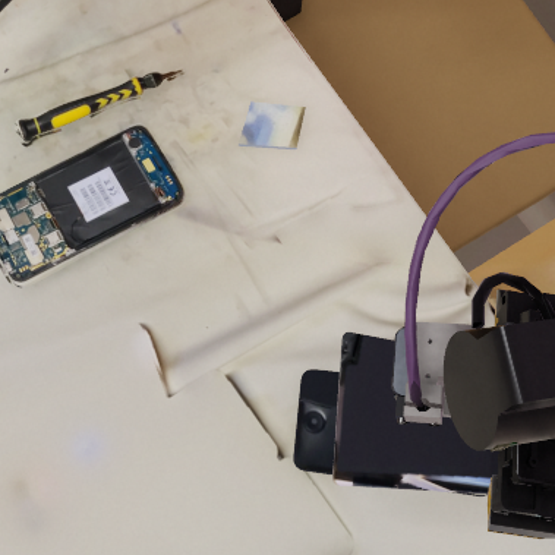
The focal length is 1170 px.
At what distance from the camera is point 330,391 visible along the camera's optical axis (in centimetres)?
80.8

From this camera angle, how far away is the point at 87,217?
0.84 meters

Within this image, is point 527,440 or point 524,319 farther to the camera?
point 524,319

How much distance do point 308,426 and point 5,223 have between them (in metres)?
0.26

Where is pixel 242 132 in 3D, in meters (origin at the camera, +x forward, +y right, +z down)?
(0.873, -0.026, -0.108)

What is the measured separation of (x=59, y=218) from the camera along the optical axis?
0.84 meters

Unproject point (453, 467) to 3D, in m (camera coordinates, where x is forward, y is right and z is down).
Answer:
(0.742, 0.109, 0.118)

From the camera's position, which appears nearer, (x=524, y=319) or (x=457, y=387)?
(x=457, y=387)

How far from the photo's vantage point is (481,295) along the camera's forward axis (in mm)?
579

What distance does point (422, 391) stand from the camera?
0.63 metres

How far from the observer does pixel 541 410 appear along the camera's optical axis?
54.5 cm

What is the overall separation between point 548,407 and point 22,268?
41.8cm

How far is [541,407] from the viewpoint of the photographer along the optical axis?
1.783 ft

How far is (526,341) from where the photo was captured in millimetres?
531

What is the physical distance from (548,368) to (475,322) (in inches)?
1.97

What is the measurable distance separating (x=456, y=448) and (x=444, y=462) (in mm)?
11
